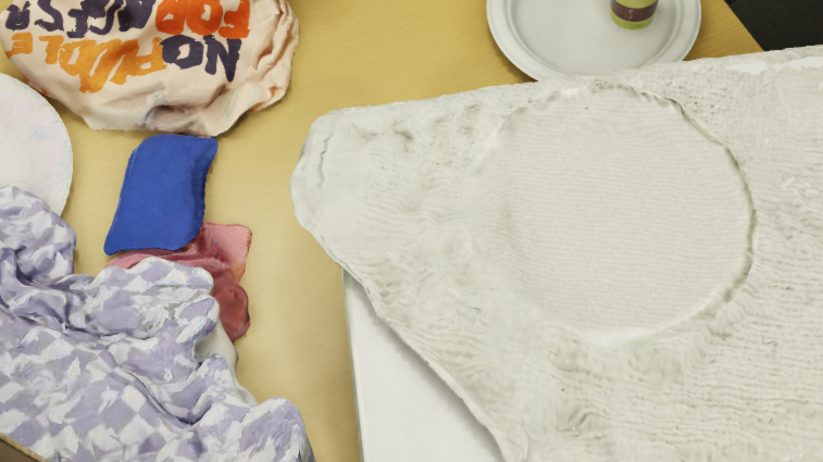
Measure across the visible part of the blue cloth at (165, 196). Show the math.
Real size ≈ 6.4 cm
Endpoints: (121, 188), (205, 205)
Size in pixels = √((205 - 121)² + (205 - 188)²) = 86 px
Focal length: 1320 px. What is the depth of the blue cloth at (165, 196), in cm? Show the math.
Distance = focal length × real size / size in pixels = 1320 × 6.4 / 86 = 98.2 cm
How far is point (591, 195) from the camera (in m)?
0.81
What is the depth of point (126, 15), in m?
1.02
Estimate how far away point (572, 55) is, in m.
1.06
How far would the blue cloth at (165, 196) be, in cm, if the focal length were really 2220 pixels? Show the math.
Distance = focal length × real size / size in pixels = 2220 × 6.4 / 86 = 165.2 cm
